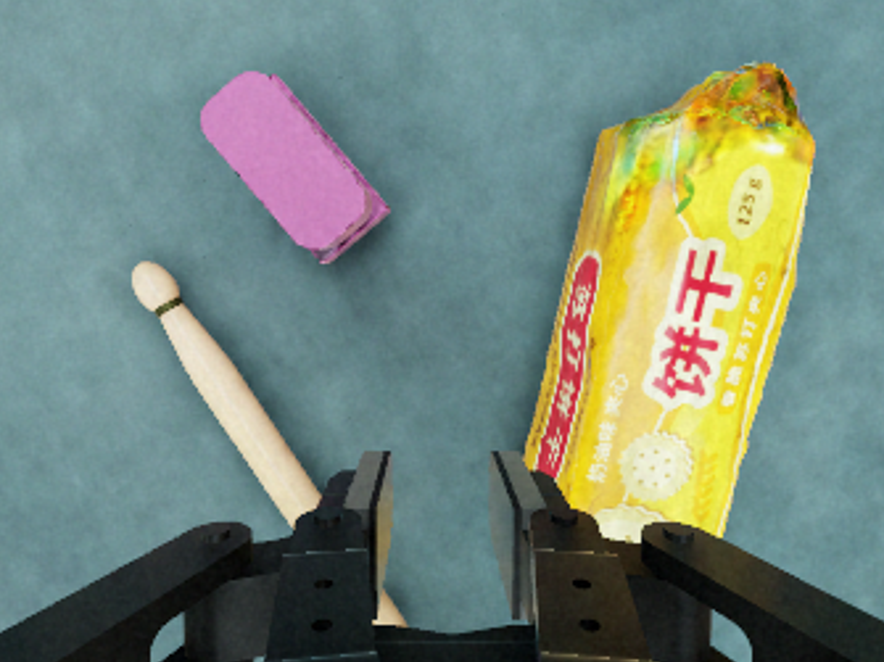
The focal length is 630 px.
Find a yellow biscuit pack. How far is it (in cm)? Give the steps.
Location: (721, 220)
Opposite edges: (567, 272), (783, 322)
Apparent size = sqrt((783 - 567)^2 + (322 - 272)^2) = 222 px
Physical size ≈ 6.8 cm
Distance = focal length * physical size / apparent size = 630 * 6.8 / 222 = 19.3 cm
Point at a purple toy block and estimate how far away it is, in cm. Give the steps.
Location: (315, 170)
Opposite edges: (226, 87), (355, 241)
Apparent size = sqrt((355 - 226)^2 + (241 - 87)^2) = 201 px
Physical size ≈ 6.5 cm
Distance = focal length * physical size / apparent size = 630 * 6.5 / 201 = 20.4 cm
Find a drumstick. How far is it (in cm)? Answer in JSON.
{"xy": [199, 360], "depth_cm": 23.0}
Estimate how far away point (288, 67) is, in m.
0.238
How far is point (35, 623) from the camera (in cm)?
8.2
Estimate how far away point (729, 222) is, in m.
0.185
